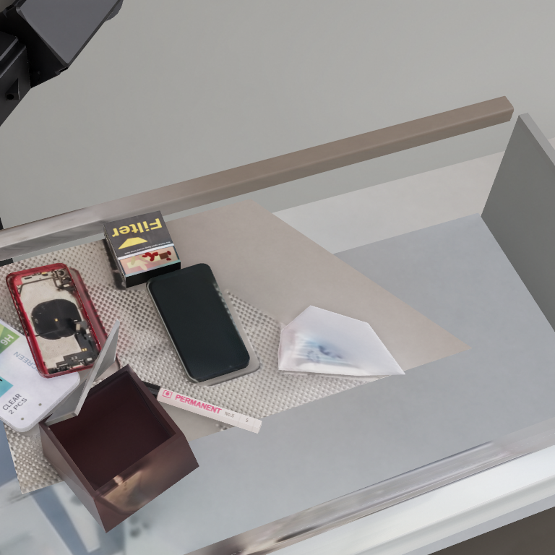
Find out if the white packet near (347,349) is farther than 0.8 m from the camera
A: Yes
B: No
A
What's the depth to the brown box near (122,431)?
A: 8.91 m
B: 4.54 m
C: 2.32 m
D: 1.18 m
D
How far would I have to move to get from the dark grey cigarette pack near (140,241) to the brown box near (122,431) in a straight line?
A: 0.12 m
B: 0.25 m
B
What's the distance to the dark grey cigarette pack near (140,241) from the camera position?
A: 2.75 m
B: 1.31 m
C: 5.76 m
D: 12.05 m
B
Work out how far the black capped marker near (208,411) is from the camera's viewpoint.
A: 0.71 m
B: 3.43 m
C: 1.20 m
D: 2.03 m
C
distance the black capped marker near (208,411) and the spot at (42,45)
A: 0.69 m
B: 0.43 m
B
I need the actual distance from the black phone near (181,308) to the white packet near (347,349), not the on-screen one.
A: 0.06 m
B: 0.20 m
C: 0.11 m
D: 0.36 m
B
